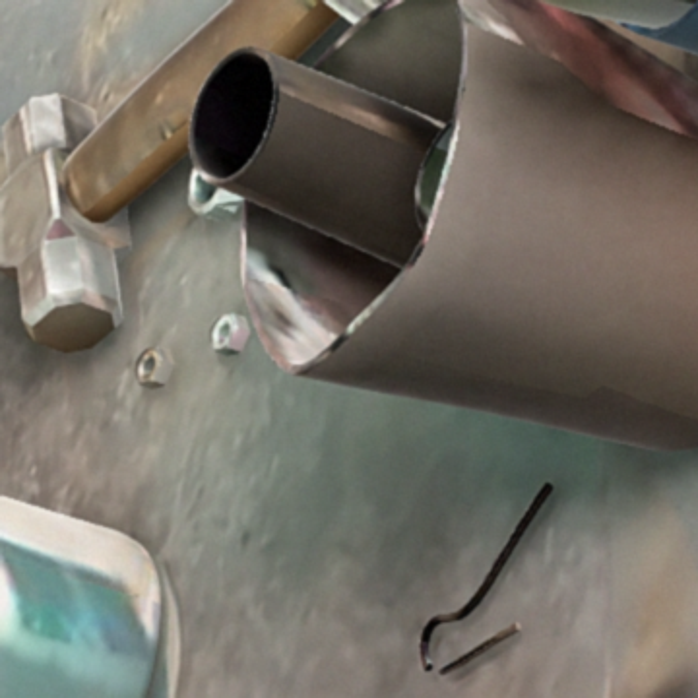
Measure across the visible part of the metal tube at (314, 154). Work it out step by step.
Actual span ~ 3.9 cm
Endpoints: (287, 216), (346, 83)
Span in pixels = sqrt((346 - 287)**2 + (216 - 83)**2) = 145 px
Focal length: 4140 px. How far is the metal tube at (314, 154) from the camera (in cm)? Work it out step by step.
Depth = focal length * actual span / span in pixels = 4140 * 3.9 / 145 = 111.4 cm
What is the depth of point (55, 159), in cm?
139.8
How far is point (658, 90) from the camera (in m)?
1.10
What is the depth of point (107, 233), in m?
1.40
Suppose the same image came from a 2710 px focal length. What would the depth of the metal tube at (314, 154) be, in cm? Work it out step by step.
Depth = focal length * actual span / span in pixels = 2710 * 3.9 / 145 = 72.9 cm
